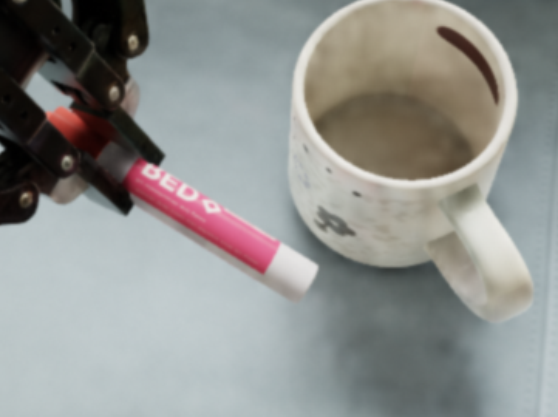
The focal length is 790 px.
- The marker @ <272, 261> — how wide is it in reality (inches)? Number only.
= 0.7
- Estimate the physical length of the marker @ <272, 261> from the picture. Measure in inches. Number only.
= 3.6
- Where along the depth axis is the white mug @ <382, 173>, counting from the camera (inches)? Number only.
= 16.0
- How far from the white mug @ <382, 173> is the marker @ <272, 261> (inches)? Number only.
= 5.4
